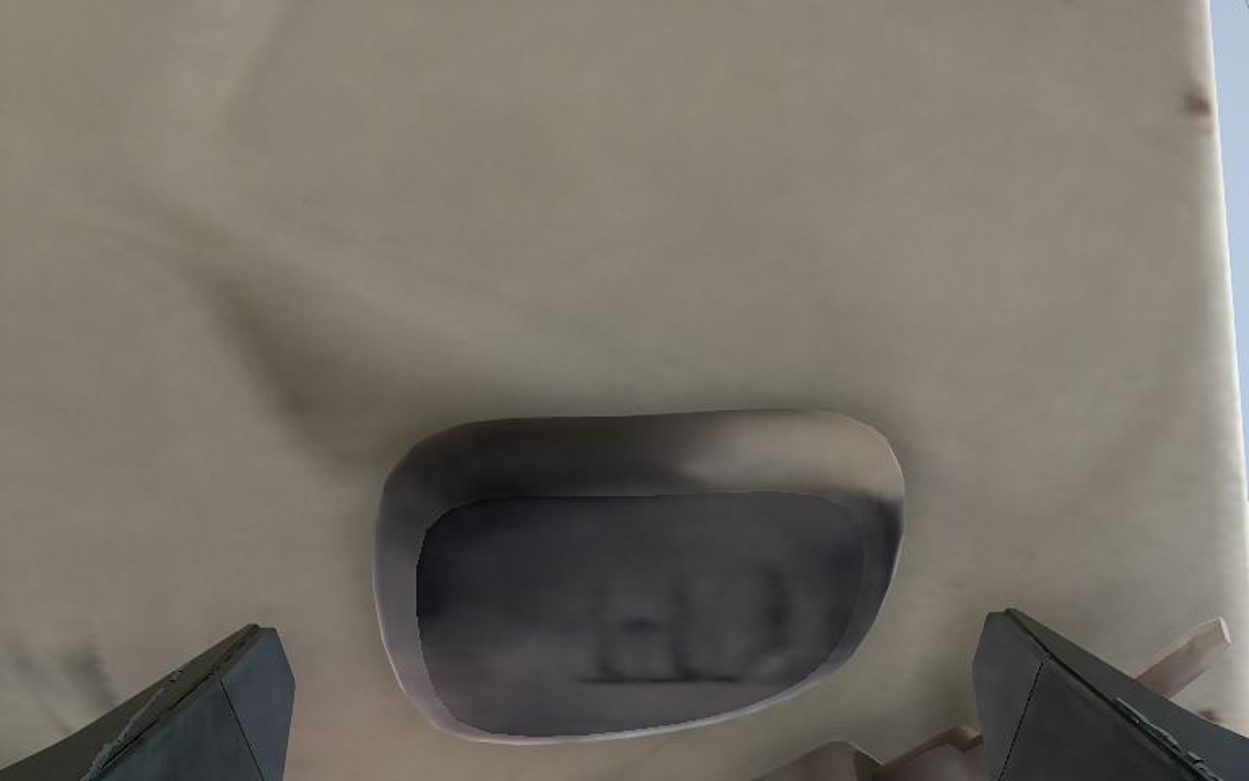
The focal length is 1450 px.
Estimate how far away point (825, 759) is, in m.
0.178
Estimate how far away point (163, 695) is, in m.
0.122
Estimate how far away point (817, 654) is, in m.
0.159
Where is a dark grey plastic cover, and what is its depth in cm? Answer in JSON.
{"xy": [591, 633], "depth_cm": 15.7}
